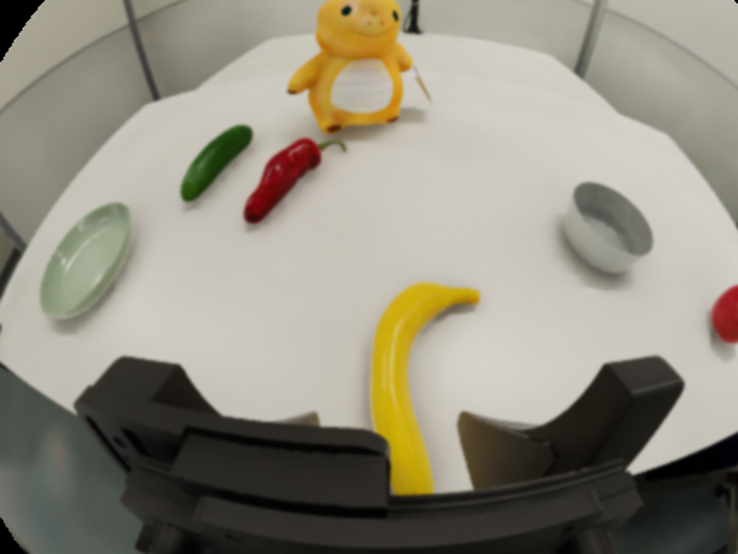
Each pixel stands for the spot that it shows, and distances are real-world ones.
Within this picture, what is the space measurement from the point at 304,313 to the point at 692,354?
0.452 meters

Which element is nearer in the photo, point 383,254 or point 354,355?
point 354,355

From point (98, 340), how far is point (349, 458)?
1.294ft

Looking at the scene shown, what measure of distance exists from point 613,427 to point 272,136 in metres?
0.532

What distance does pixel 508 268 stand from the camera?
11.60 inches

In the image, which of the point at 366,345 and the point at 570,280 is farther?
the point at 570,280

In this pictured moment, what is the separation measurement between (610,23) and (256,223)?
5.113 feet

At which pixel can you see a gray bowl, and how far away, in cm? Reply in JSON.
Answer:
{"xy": [618, 234], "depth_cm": 31.4}

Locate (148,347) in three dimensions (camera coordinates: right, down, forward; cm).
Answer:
(-22.9, 6.9, 26.0)

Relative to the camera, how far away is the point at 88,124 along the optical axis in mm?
805

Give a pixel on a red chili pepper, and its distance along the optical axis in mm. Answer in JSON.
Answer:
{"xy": [277, 175], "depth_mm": 333}

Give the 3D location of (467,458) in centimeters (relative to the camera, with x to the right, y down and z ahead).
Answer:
(4.6, 8.6, 12.4)

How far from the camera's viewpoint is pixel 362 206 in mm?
350

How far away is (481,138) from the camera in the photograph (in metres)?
0.436

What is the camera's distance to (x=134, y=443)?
0.128 ft

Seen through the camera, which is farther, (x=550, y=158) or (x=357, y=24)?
(x=550, y=158)

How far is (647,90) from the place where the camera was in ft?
2.423

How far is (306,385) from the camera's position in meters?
0.239

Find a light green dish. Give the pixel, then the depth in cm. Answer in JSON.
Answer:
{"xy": [91, 273], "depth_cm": 31.3}

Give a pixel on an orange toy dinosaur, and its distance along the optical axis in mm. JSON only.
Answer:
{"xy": [335, 79], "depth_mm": 367}

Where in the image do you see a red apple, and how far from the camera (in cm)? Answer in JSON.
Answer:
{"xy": [728, 311], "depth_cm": 19.3}

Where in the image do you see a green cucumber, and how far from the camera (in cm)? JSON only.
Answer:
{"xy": [235, 144], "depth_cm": 40.3}

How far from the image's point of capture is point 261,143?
0.448 metres
